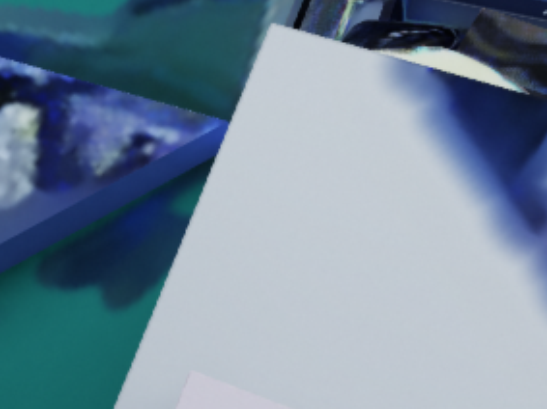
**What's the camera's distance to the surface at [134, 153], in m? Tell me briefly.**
The surface at [134, 153] sits about 1.38m away.

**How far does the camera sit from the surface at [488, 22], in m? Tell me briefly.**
1.30m.

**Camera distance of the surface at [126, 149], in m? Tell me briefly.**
The depth is 1.39m.

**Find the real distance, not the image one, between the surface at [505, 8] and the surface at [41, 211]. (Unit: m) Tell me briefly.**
Best guess: 0.54m.

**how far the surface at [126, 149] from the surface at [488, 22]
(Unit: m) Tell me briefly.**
Roughly 0.40m in a straight line.

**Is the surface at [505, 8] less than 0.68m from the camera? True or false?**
false

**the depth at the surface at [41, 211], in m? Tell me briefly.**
1.38m or so.

